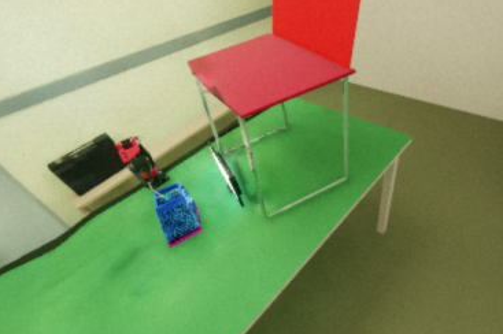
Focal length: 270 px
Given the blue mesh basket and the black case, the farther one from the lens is the black case.
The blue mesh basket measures 150 millimeters across.
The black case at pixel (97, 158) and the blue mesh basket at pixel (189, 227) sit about 1435 millimeters from each other.
